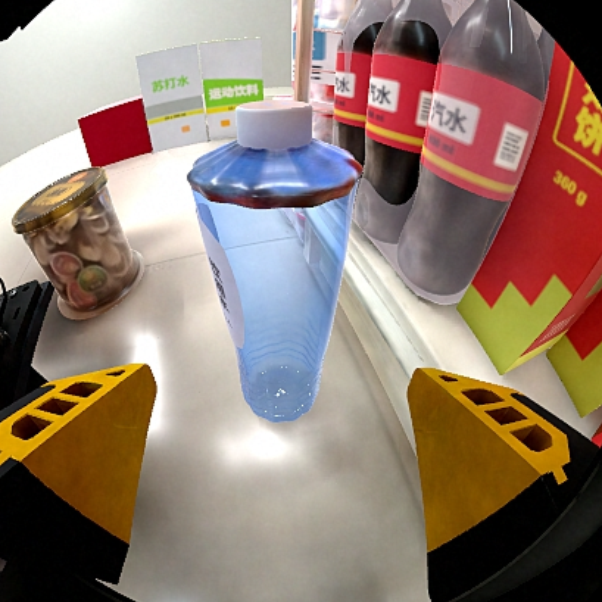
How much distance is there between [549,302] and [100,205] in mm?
457

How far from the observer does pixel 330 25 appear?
0.233m

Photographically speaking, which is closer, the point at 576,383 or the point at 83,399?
the point at 83,399

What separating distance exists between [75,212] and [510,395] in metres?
0.410

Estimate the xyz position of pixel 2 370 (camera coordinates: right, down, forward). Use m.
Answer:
(-0.225, 0.048, 0.127)

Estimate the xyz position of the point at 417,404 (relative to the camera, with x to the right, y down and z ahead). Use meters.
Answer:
(0.041, 0.035, 0.091)

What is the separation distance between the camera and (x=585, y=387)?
0.142m

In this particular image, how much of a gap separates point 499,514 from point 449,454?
0.086 ft

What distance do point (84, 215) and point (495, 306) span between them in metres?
0.430

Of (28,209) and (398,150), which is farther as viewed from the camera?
(28,209)

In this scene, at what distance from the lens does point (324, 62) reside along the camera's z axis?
0.895 feet

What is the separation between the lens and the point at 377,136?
7.80 inches

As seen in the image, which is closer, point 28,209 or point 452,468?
point 452,468

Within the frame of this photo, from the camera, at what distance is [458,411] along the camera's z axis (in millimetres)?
66

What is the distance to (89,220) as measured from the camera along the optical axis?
28.2 centimetres

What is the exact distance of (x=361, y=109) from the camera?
223mm

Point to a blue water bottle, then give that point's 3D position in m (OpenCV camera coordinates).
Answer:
[286, 323], at (-0.008, 0.011, 0.149)

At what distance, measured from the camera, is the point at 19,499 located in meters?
0.025

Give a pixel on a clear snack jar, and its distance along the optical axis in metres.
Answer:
(90,278), 0.319 metres
